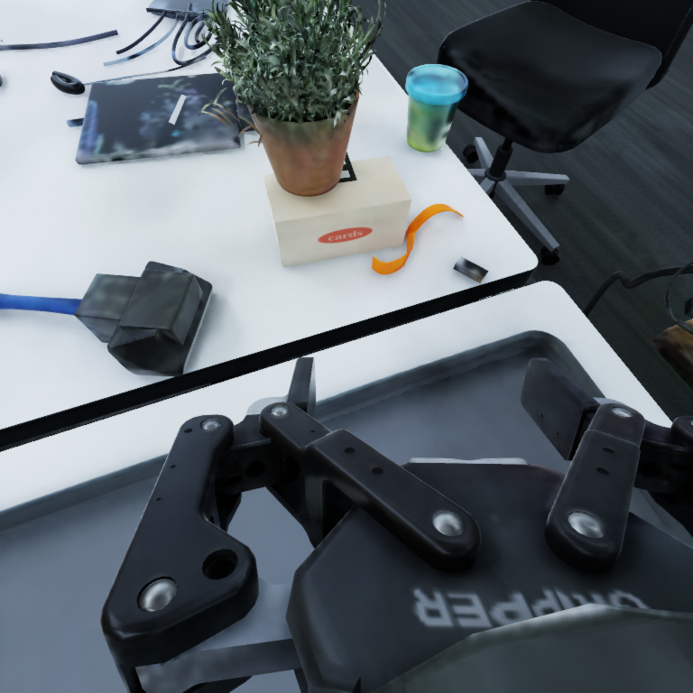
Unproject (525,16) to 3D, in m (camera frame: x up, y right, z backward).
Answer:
(1.001, 0.544, -1.184)

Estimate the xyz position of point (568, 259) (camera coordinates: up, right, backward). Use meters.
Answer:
(0.318, 0.810, -1.426)

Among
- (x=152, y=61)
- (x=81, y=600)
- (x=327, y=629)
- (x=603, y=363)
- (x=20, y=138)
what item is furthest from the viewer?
(x=152, y=61)

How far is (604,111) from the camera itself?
0.970 meters

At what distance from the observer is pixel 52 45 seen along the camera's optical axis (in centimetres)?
62.4

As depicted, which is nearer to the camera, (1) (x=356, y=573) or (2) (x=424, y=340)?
(1) (x=356, y=573)

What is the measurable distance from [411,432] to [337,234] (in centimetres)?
20.5

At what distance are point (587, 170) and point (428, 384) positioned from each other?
6.045ft

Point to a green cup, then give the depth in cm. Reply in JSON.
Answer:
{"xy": [429, 129], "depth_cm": 47.8}

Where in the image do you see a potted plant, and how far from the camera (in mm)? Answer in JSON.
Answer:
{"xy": [316, 89], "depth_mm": 281}

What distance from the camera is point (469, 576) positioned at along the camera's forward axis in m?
0.069

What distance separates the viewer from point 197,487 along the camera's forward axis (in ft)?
0.277

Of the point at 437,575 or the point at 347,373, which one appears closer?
the point at 437,575

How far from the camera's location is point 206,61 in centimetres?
61.7

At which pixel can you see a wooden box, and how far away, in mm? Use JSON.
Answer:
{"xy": [341, 221], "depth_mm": 374}

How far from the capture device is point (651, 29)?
1.087 m

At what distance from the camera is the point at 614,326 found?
128.3cm

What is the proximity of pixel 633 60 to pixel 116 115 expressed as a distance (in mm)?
1301

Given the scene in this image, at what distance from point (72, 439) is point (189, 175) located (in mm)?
333

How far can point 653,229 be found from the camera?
151.1 cm
